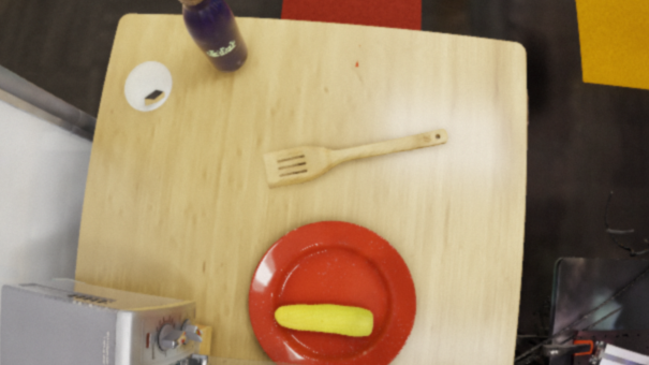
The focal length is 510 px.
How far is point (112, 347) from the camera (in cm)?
51.6
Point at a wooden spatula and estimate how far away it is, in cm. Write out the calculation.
Location: (322, 161)
Edges: (266, 171), (447, 135)
Span in pixels = √((447 - 266)² + (171 - 135)²) = 185 px
Real span ≈ 29.9 cm
Depth = focal length · real span / span in pixels = 510 · 29.9 / 185 = 82.4 cm
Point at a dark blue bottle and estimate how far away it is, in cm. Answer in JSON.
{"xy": [219, 24], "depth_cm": 68.3}
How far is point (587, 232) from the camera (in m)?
1.595
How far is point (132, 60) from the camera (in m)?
0.852
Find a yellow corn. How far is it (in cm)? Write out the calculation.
Location: (318, 322)
Edges: (274, 312), (373, 323)
Span in pixels = √((373 - 274)² + (323 - 312)²) = 100 px
Real span ≈ 15.0 cm
Depth = focal length · real span / span in pixels = 510 · 15.0 / 100 = 76.5 cm
